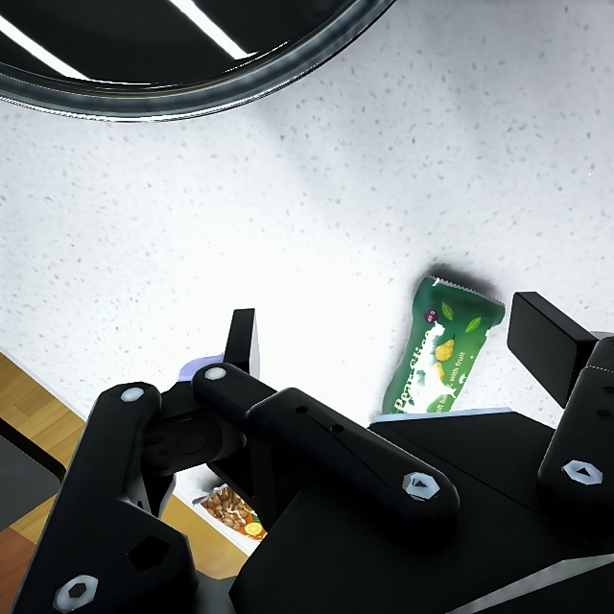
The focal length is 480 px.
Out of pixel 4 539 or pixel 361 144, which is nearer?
pixel 361 144

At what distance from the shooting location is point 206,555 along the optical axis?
5.393ft

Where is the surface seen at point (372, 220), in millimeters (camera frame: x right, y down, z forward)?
(37, -49, 270)

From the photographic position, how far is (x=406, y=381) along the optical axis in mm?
292

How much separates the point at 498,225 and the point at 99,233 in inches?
8.92

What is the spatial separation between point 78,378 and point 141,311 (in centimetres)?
6.7

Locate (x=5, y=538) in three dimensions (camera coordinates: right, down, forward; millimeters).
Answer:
(-989, 760, 1563)

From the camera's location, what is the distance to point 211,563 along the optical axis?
1662 millimetres

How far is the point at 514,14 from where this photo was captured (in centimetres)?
22.9

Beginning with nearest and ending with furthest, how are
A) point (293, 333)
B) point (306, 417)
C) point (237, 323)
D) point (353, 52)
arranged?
point (306, 417)
point (237, 323)
point (353, 52)
point (293, 333)

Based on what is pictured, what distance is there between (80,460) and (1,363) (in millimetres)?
1428

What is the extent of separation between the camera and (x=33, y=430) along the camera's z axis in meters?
1.379

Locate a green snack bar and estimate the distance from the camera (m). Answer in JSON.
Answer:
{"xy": [447, 361], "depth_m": 0.282}

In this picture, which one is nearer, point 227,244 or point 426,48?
point 426,48

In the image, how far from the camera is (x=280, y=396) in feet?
0.314

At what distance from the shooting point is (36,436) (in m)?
1.390

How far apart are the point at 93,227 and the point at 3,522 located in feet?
1.382

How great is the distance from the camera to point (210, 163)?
0.253 meters
